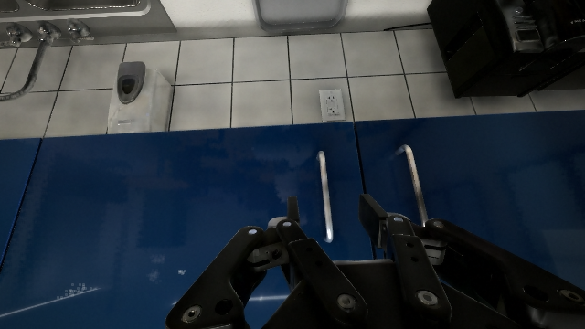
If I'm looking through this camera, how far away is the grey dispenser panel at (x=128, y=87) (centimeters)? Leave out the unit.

63.3

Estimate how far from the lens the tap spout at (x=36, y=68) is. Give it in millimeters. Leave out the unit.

694

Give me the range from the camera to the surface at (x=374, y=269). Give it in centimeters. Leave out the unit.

8.9

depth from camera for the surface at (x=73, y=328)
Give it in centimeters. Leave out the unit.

23.5

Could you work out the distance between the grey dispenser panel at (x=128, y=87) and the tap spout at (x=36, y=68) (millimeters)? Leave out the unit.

355

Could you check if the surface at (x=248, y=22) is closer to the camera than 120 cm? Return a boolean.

True

